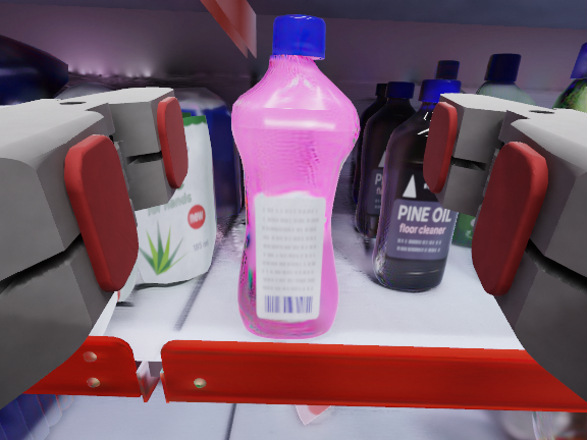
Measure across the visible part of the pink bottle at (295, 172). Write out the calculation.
Real size ≈ 19.4 cm
Endpoints: (295, 55), (295, 339)
Apparent size = 339 - 55 = 284 px
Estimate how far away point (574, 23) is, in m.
0.534
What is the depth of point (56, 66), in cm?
44.0
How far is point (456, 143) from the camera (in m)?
0.107
